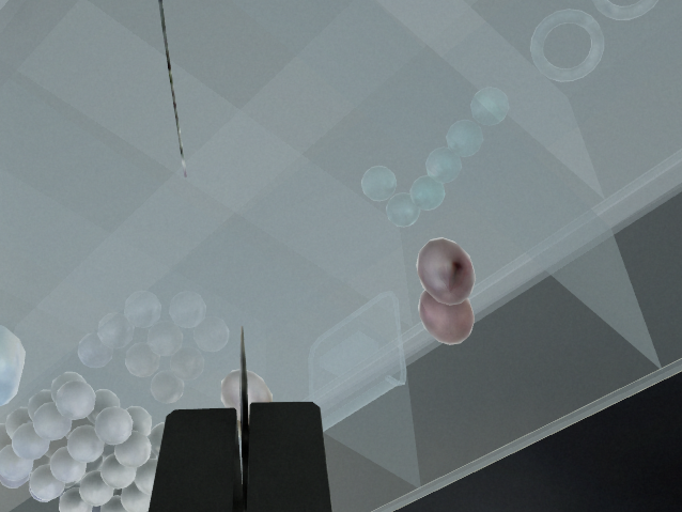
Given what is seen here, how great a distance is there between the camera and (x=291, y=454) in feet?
0.297

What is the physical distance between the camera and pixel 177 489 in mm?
87

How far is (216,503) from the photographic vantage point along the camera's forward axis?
86 millimetres

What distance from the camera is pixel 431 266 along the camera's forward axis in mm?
173

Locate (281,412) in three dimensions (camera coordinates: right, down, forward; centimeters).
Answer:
(-0.6, 1.6, 9.6)

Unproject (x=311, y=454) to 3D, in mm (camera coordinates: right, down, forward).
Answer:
(-3, 19, 91)

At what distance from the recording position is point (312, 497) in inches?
3.39

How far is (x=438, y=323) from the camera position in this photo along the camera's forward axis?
182 millimetres

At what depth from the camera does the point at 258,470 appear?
0.089 meters

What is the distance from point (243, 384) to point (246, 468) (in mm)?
13

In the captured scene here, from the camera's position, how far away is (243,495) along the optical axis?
102 mm

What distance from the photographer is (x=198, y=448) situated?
0.092 meters

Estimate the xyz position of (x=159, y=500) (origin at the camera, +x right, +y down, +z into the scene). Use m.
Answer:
(-0.017, 0.023, 0.086)
